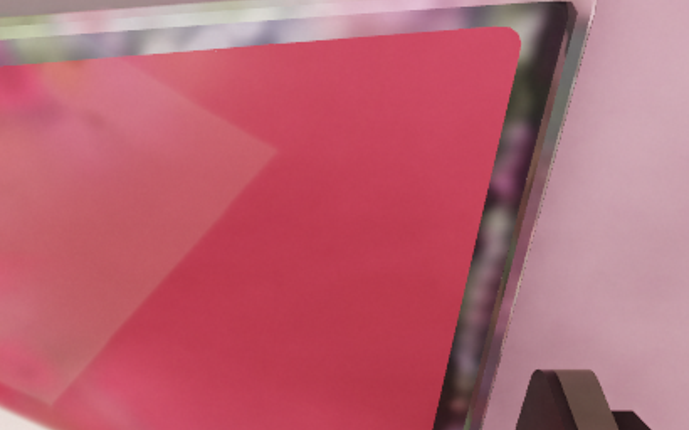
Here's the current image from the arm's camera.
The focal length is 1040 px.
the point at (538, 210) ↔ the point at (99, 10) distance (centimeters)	6
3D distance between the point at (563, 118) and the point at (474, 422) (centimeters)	5
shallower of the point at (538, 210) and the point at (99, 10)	point at (99, 10)
